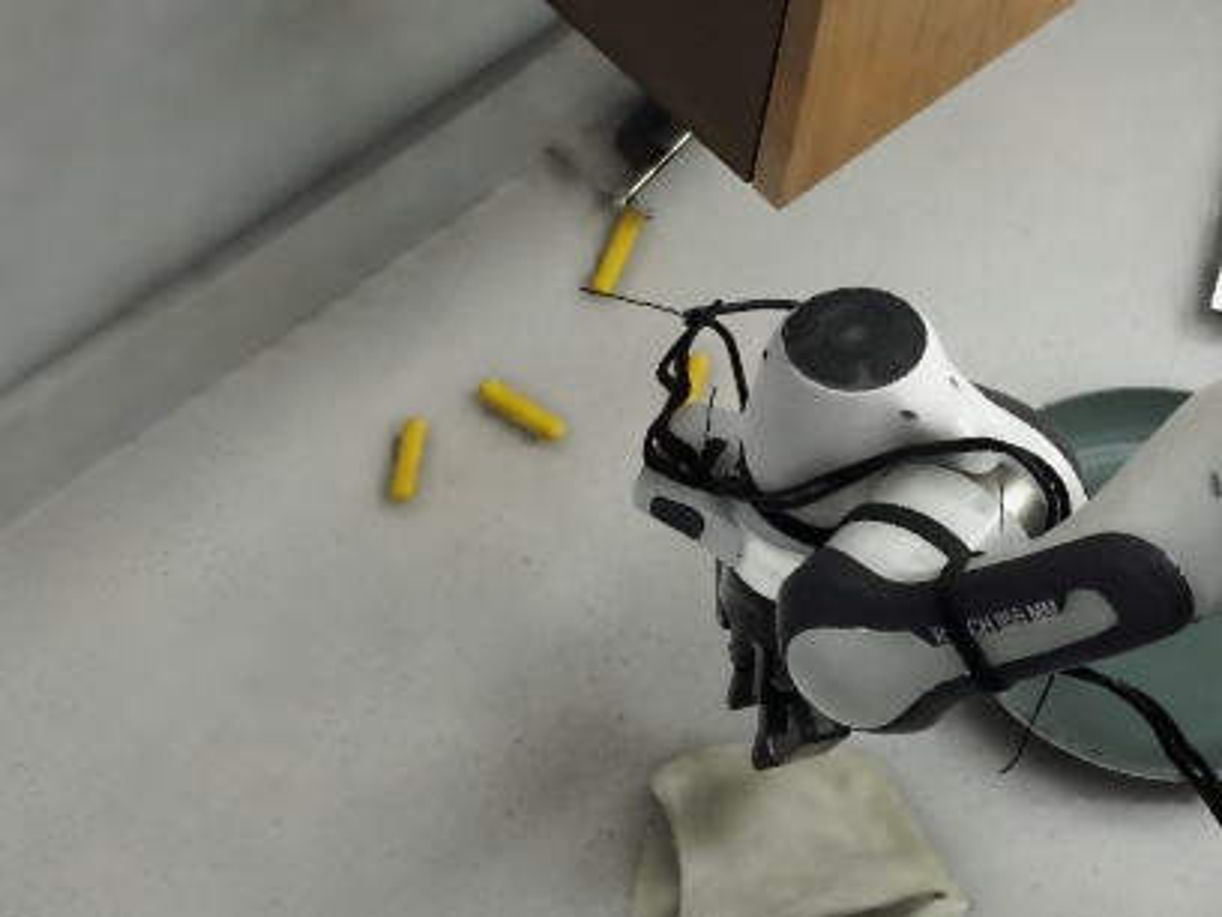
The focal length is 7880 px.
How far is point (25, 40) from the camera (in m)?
3.808
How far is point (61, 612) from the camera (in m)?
4.103
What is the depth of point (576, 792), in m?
4.095
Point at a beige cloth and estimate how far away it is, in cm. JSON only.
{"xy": [807, 882], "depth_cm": 405.0}
